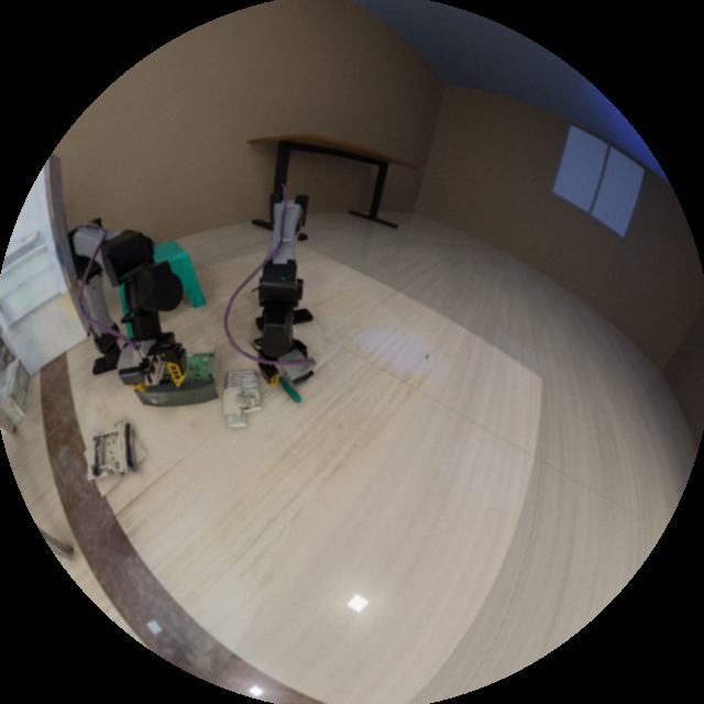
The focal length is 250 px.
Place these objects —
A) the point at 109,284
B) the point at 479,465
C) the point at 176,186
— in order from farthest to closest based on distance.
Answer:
1. the point at 176,186
2. the point at 109,284
3. the point at 479,465

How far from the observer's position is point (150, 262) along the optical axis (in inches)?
11.82

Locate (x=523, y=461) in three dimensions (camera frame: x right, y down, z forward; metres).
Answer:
(0.504, 0.322, 0.561)

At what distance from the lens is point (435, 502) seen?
46.3 cm

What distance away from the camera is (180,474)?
1.306 feet

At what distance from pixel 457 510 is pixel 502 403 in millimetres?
435

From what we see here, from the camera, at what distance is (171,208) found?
1.218m

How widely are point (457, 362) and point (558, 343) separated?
995mm

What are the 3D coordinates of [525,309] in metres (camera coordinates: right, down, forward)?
(1.240, -0.303, 1.461)

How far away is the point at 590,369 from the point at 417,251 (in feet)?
5.152

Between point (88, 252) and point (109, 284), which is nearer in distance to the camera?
point (88, 252)

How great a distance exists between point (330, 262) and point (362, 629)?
4.858ft

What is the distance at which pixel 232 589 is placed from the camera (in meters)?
0.259

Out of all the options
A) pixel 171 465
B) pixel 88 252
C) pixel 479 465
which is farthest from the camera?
pixel 479 465

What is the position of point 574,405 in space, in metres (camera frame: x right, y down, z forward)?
(1.008, 0.241, 0.785)

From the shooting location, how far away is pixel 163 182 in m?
1.048

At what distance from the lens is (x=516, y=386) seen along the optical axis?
808 millimetres

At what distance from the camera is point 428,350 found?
87.1cm

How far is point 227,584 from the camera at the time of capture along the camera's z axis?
0.862ft

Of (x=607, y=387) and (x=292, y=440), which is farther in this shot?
(x=607, y=387)

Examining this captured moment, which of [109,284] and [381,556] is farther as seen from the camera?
[109,284]

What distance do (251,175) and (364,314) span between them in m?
1.665

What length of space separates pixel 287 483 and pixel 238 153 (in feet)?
7.012
